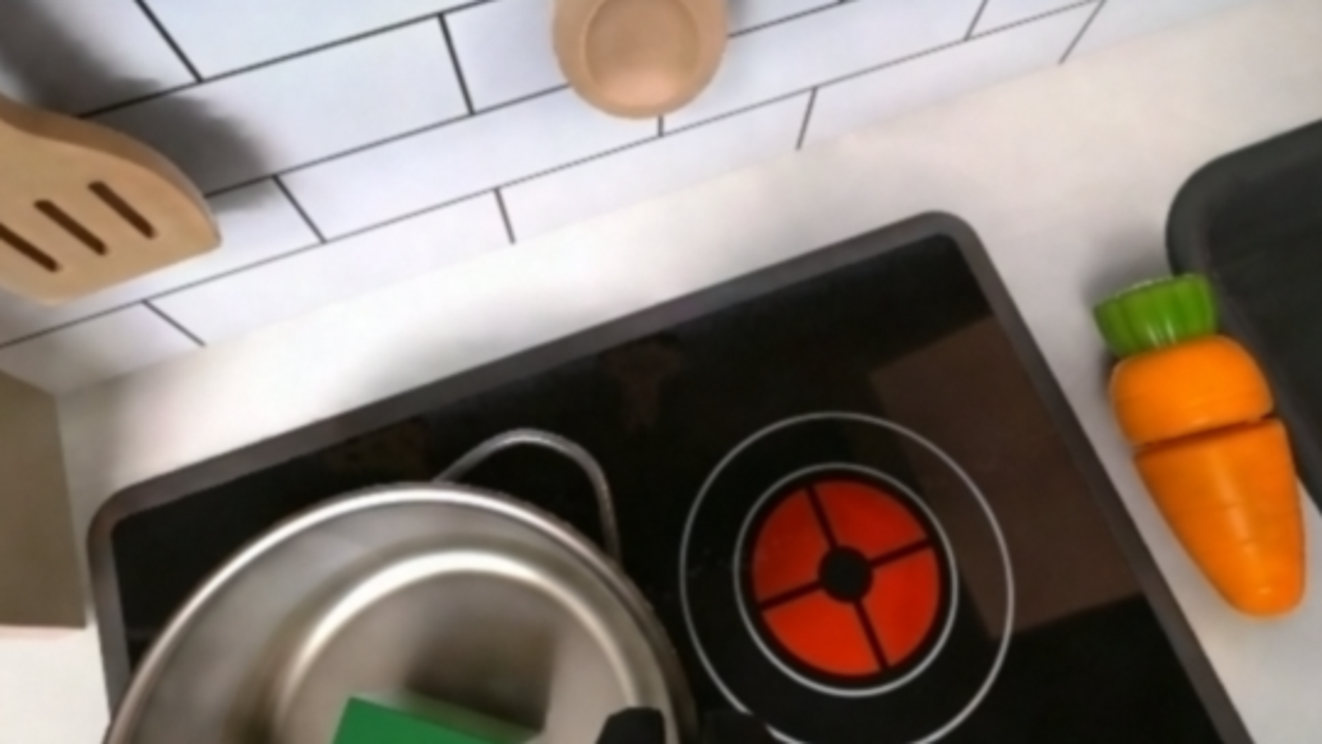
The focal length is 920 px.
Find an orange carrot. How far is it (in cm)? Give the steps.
Location: (1239, 527)
Edge pixels: (1205, 430), (1248, 616)
Apparent span = sqrt((1248 - 1205)**2 + (616 - 430)**2) = 191 px
Real span ~ 4.9 cm
Depth = focal length * real span / apparent span = 920 * 4.9 / 191 = 23.6 cm
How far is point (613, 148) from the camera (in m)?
0.26
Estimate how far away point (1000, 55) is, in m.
0.29
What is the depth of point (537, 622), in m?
0.23
